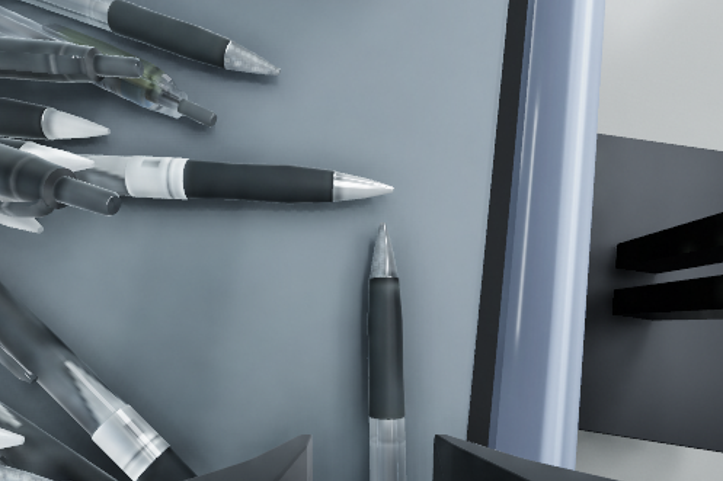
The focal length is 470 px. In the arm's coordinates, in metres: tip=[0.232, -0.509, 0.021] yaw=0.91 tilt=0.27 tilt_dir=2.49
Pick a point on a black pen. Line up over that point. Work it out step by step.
Black pen: at (95, 64)
Going straight down, the gripper lands at: (367, 442)
Gap right in the picture: about -0.068 m
Gap up in the picture: about 0.096 m
Picture right, in the arm's axes = (cos(yaw), sin(yaw)) = (cos(0.91), sin(0.91)) = (0.614, 0.790)
Picture up, in the arm's axes = (-sin(yaw), cos(yaw)) = (-0.790, 0.614)
Move = gap right * picture right + gap up * picture up = -0.068 * (0.614, 0.790) + 0.096 * (-0.790, 0.614) = (-0.118, 0.005) m
Target = tip + move = (0.232, -0.509) + (-0.118, 0.005) = (0.114, -0.504) m
Distance to move = sqrt((-0.118)^2 + 0.005^2) = 0.118 m
Lined up before moving (within 0.02 m)? 0.118 >= 0.02, so no
